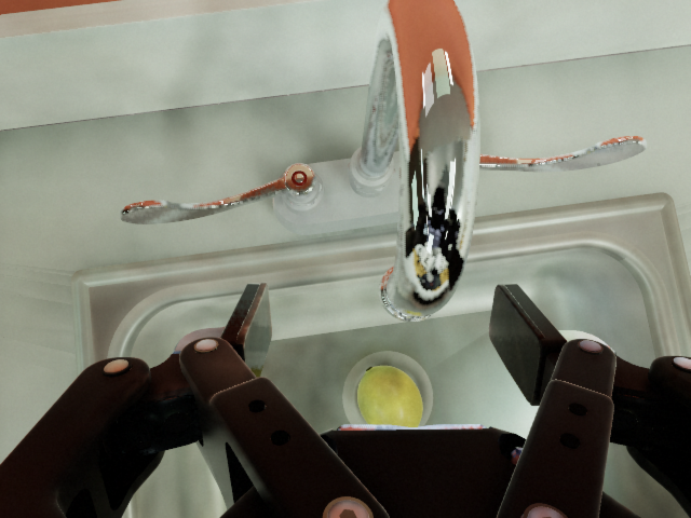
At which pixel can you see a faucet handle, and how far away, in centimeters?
[601,149], 25.0 centimeters

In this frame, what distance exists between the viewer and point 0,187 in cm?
34.5

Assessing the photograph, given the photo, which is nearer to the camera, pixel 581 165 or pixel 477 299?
pixel 581 165

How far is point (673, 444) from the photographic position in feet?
0.32

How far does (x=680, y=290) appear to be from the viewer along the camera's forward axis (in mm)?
338

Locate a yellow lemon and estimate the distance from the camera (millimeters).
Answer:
(388,383), 388 millimeters

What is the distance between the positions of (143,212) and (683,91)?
0.43 m

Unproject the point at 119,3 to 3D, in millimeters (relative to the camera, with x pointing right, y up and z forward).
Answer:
(-132, 148, 252)

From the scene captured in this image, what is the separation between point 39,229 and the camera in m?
0.34

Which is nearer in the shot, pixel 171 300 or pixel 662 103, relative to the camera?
pixel 171 300

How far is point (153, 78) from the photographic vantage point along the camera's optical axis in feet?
1.01

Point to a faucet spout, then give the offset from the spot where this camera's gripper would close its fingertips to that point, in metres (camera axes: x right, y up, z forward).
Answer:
(439, 137), offset (0.010, 0.042, -0.056)

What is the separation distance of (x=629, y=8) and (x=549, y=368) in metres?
0.32

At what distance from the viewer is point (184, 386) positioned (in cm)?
9.7

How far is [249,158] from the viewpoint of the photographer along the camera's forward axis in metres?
0.35

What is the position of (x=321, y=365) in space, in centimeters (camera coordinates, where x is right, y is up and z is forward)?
(-2.5, -10.8, 44.1)

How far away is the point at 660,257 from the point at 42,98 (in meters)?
0.48

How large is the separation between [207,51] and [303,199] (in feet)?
0.38

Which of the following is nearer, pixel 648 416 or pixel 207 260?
pixel 648 416

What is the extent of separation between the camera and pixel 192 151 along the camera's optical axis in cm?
35.0
